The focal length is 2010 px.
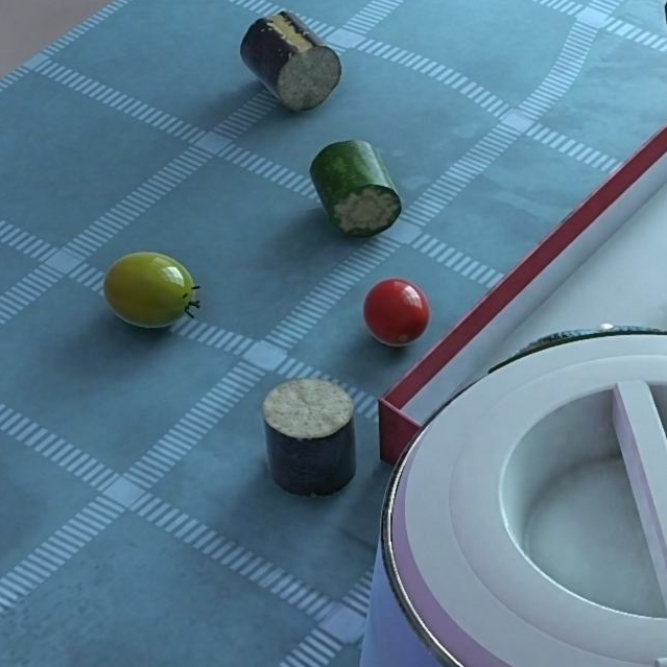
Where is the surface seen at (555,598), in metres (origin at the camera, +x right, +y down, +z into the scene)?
(0.044, 0.053, 0.398)

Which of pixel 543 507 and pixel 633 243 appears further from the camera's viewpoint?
pixel 633 243

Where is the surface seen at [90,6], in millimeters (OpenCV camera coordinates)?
(-243, -327, 2024)

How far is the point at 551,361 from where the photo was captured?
0.45m

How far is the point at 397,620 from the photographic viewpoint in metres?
0.42

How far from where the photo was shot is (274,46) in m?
0.88

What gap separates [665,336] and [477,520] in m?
0.08

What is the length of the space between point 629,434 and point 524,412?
0.078ft

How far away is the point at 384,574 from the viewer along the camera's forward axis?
0.42 meters

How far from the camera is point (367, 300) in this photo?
774 mm

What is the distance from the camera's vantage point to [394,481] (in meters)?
0.44

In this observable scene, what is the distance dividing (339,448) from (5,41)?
1.35 m

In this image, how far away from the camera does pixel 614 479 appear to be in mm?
447

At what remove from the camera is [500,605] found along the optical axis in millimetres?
400

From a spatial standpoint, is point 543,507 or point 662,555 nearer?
point 662,555

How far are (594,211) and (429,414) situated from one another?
11.6 centimetres
